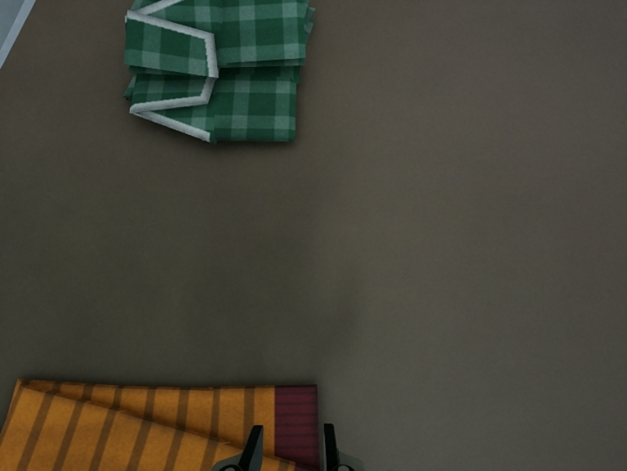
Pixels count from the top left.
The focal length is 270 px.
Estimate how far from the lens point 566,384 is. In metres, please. 0.200
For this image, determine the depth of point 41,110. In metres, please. 0.282
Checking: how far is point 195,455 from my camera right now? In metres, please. 0.190
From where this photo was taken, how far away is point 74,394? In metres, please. 0.207
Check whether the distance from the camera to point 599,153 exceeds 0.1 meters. yes
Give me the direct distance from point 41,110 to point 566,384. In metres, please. 0.540
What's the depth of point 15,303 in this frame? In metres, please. 0.232
